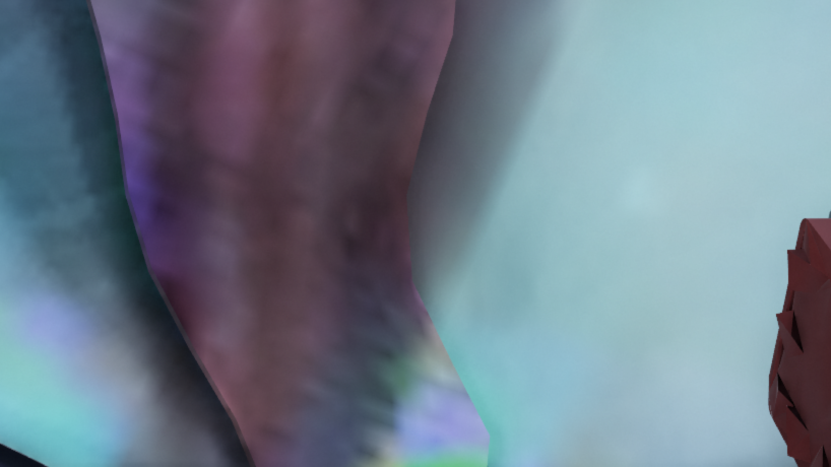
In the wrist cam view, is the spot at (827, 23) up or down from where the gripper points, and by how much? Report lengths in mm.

Up 3 millimetres.

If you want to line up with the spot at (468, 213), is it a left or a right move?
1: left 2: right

2: right

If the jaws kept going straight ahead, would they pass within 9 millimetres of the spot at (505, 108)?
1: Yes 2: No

2: No

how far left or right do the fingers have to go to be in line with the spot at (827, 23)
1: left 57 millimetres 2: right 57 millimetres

2: right 57 millimetres

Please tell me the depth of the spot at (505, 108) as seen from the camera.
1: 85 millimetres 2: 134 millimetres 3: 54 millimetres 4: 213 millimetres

2: 134 millimetres

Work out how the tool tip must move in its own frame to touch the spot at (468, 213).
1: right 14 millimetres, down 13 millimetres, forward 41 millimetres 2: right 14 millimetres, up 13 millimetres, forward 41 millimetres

1: right 14 millimetres, down 13 millimetres, forward 41 millimetres

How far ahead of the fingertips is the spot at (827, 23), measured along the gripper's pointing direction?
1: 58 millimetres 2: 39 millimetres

1: 58 millimetres

